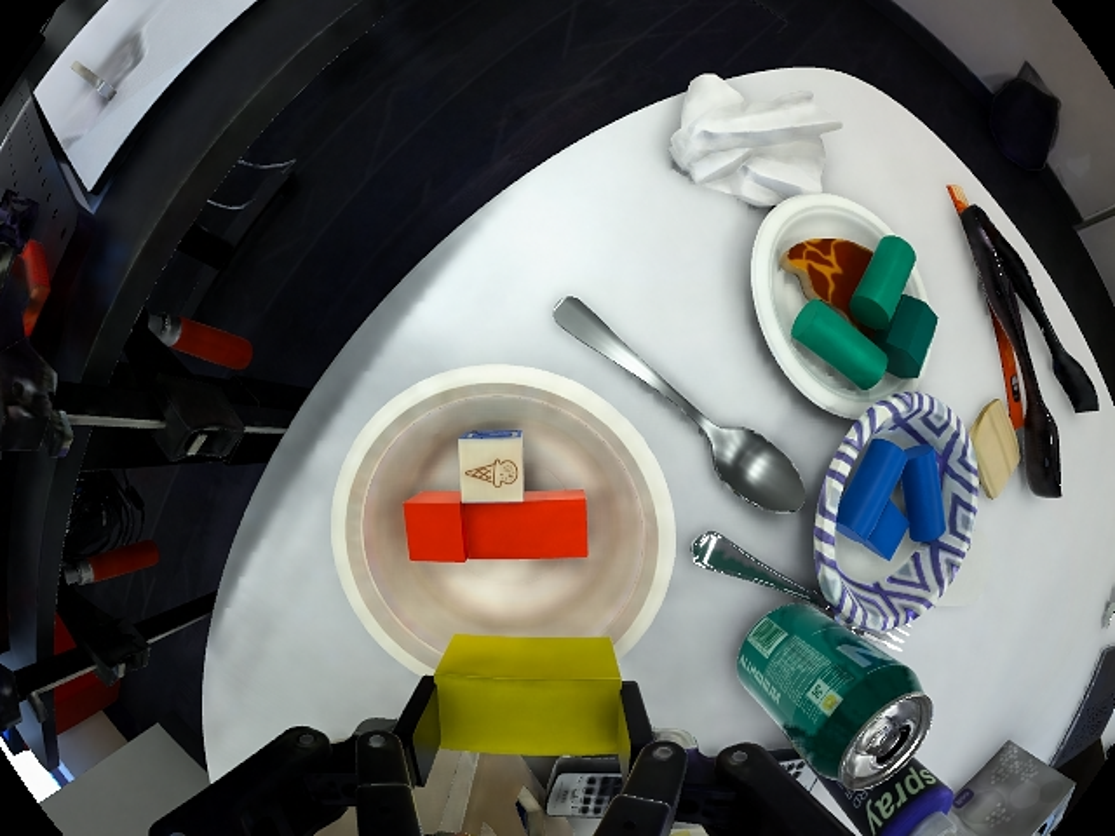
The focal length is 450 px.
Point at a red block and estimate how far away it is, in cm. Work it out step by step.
Pixel: (537, 532)
Opposite edges: (465, 528), (586, 523)
Span in the image = √((586 − 465)² + (528 − 523)²) = 121 px
True span ≈ 5.8 cm
Depth = focal length × true span ÷ span in the image = 450 × 5.8 ÷ 121 = 21.6 cm
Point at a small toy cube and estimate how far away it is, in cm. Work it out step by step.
Pixel: (504, 471)
Opposite edges: (459, 466), (522, 466)
Span in the image = 522 − 459 = 63 px
True span ≈ 2.9 cm
Depth = focal length × true span ÷ span in the image = 450 × 2.9 ÷ 63 = 20.7 cm
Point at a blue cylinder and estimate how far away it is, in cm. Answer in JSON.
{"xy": [915, 472], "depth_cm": 21.6}
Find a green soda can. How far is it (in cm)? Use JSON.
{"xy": [833, 685], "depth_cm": 14.6}
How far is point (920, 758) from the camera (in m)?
0.234
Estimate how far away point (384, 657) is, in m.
0.240
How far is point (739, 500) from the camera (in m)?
0.243
